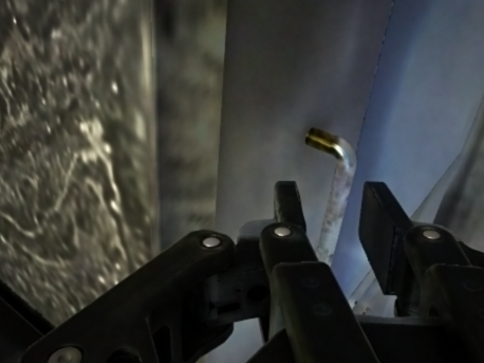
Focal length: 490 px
Q: Does the hand's line of travel pass the spot at (276,164) at a distance of 40 millimeters or less? Yes or no?
A: Yes.
Q: How far ahead of the fingertips, along the approach axis, is the spot at (276,164)?
A: 86 millimeters.
